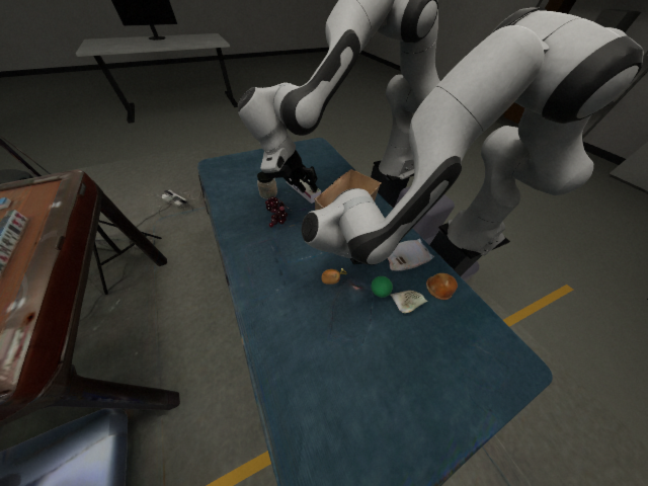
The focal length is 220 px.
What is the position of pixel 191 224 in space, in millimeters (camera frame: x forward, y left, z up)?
(1867, 1121, 159)

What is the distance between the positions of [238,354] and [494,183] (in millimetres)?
1422

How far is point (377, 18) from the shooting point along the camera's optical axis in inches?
20.91

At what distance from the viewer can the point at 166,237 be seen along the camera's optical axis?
1770mm

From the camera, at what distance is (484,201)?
2.297 ft

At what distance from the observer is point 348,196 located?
48.1cm

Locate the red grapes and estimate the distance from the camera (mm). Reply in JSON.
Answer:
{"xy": [269, 203], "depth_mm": 909}

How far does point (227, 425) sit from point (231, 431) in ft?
0.11

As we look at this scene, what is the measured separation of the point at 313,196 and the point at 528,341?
1587 mm

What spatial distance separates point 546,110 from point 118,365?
1.92m

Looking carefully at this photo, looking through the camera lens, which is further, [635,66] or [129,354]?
[129,354]

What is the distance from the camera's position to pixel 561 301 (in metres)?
1.53

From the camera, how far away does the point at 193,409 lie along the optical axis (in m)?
1.10

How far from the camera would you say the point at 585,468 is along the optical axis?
1012mm

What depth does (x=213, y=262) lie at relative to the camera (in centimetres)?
163.6

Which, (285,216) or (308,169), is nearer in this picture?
(308,169)

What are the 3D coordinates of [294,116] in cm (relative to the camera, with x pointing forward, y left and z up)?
(51.7, 7.0, 29.6)

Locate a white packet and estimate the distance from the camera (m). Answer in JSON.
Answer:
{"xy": [409, 298], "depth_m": 0.677}

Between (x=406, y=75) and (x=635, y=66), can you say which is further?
(x=406, y=75)
